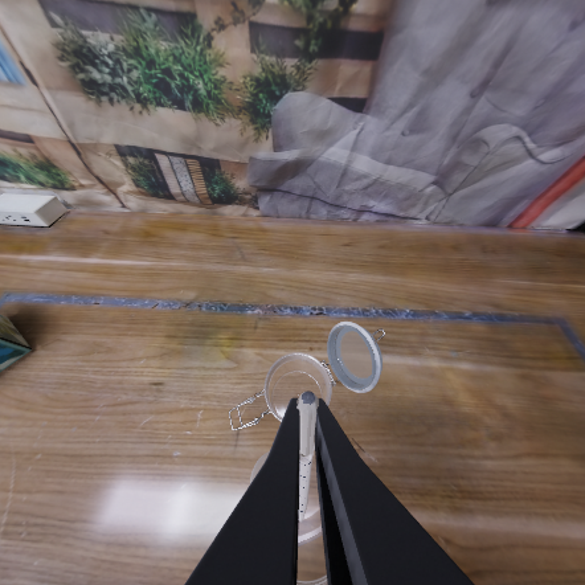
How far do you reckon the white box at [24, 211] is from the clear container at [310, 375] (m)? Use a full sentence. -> Measured point to point, the white box at [24, 211] and the clear container at [310, 375] are 0.740m apart.
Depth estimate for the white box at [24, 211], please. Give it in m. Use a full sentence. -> The range from the camera to the white box at [24, 211] is 0.515m.
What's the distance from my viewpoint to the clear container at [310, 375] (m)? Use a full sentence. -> Relative to the camera, the clear container at [310, 375] sits at a depth of 0.360m.
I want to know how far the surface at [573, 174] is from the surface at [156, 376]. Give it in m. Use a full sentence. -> Measured in 3D, the distance from the surface at [573, 174] to the surface at [156, 376] is 0.855m.
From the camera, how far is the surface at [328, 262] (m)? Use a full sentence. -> In camera coordinates, the surface at [328, 262] has a depth of 0.485m.
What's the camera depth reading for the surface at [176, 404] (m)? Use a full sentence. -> The camera sees the surface at [176, 404] at a depth of 0.341m.
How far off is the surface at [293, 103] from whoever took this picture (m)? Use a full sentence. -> The camera's distance to the surface at [293, 103] comes out to 0.346m.
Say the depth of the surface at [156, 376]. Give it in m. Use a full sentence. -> Relative to the camera, the surface at [156, 376] sits at a depth of 0.361m.
